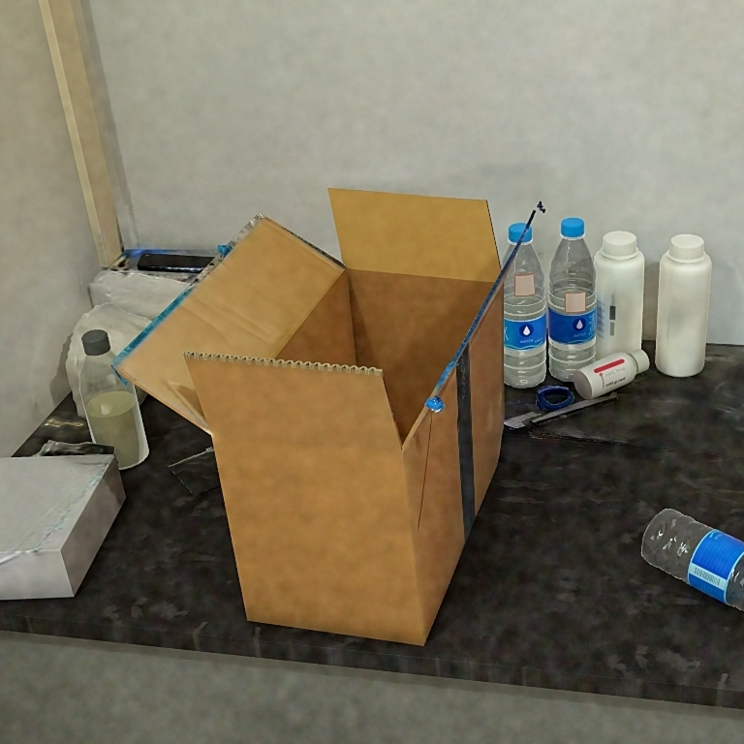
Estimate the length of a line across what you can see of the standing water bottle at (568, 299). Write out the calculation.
Physical span ≈ 6.3 cm
Endpoints: (548, 299), (596, 299)
Span in the image = 596 − 548 = 48 px
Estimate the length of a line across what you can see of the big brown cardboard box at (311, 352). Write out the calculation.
Physical span ≈ 49.2 cm
Endpoints: (272, 623), (336, 188)
Span in the image = √((336 − 272)² + (623 − 188)²) = 440 px
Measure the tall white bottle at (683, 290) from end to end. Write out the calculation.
Physical span ≈ 19.3 cm
Endpoints: (677, 376), (688, 234)
Span in the image = √((688 − 677)² + (376 − 234)²) = 142 px
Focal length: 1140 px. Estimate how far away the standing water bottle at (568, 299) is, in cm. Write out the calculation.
Distance from the camera = focal length × physical span / span in the image = 1140 × 6.3 / 48 = 149.6 cm
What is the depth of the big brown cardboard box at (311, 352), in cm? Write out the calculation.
Distance from the camera = focal length × physical span / span in the image = 1140 × 49.2 / 440 = 127.5 cm
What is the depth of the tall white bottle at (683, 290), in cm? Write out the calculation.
Distance from the camera = focal length × physical span / span in the image = 1140 × 19.3 / 142 = 154.9 cm
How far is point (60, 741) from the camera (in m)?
1.309
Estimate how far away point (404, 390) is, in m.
1.394
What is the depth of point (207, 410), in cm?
101.7
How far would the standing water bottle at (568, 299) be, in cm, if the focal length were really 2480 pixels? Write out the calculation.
Distance from the camera = focal length × physical span / span in the image = 2480 × 6.3 / 48 = 325.5 cm
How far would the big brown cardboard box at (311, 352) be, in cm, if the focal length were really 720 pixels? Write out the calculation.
Distance from the camera = focal length × physical span / span in the image = 720 × 49.2 / 440 = 80.5 cm
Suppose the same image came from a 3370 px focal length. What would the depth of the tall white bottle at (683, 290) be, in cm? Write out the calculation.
Distance from the camera = focal length × physical span / span in the image = 3370 × 19.3 / 142 = 458.0 cm
